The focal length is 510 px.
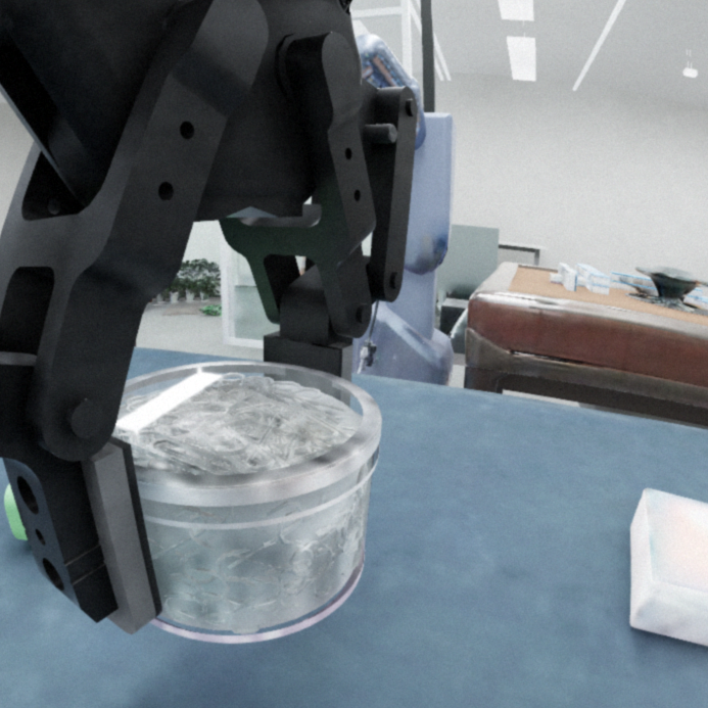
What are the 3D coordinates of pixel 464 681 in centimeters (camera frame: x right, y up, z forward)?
(3.7, -9.7, 12.8)

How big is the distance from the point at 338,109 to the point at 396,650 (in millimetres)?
149

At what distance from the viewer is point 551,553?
194 millimetres

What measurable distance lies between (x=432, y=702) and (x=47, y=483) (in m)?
0.123

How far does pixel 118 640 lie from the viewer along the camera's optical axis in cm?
13.1

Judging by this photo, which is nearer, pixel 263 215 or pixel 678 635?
pixel 263 215

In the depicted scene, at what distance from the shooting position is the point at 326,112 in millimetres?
84

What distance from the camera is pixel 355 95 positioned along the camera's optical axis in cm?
8.8

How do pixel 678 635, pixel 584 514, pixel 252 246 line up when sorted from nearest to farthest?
pixel 252 246, pixel 678 635, pixel 584 514

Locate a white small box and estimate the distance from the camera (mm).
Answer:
[677,557], 152 mm

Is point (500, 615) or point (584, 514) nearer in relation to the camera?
point (500, 615)

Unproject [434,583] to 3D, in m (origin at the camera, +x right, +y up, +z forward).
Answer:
(0.032, -0.084, 0.174)

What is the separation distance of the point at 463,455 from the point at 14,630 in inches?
9.40

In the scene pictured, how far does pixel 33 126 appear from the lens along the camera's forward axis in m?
0.058

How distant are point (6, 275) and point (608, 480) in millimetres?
288

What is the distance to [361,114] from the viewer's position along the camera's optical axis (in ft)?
0.393

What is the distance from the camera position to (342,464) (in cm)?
7.9

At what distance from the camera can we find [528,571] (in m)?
0.182
